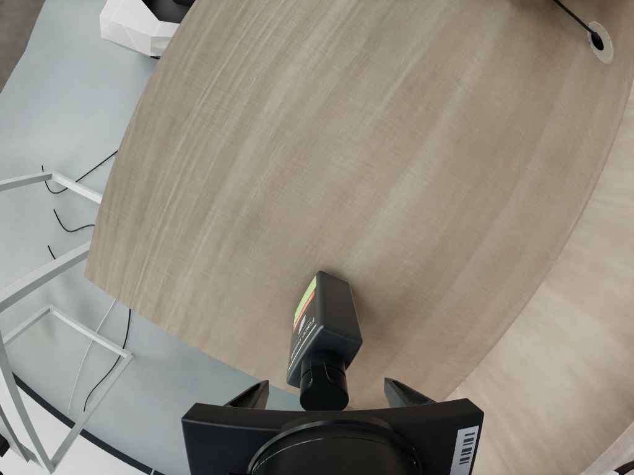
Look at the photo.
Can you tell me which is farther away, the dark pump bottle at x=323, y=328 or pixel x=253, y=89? pixel x=253, y=89
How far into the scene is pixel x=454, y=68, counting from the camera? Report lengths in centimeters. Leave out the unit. 23.6
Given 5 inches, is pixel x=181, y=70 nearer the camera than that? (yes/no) No.
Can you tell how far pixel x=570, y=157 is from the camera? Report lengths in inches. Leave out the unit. 10.1
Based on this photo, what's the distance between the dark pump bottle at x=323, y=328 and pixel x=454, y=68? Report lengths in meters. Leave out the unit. 0.254
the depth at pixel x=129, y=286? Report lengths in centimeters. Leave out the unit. 29.8
